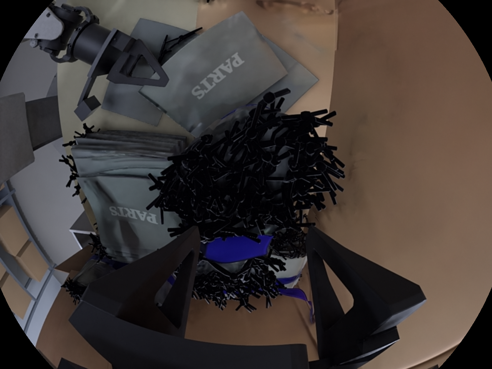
> By how much, and which way, is the printed flat bag at pixel column 221, row 76 off to the side of the gripper?
Left 0.047 meters.
> How far must I translate sideways so my jaws align with the surface at column 186, row 16?
Left 0.115 meters.
> How far in front of the tool tip does the printed flat bag at pixel column 221, row 76 sit along the approach axis, ignoring sideways offset?
About 0.202 meters.
> In gripper terms, how much left/right and up/down until the tool tip points at the surface at column 199, row 27?
Left 0.092 meters, up 0.211 meters.
> To line the hand up with the surface at column 278, row 142, how far left or right, and how far up or down?
Right 0.018 meters, up 0.046 meters.
